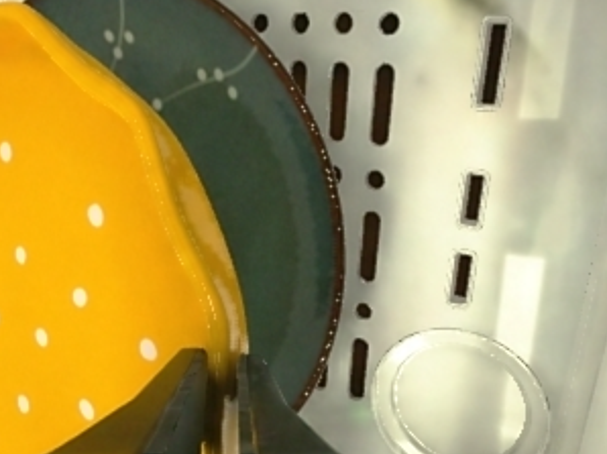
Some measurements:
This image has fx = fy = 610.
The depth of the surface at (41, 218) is 7.4 inches.
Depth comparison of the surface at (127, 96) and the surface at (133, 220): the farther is the surface at (133, 220).
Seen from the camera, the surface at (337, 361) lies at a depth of 10.9 inches.
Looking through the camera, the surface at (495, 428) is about 10.1 inches away.
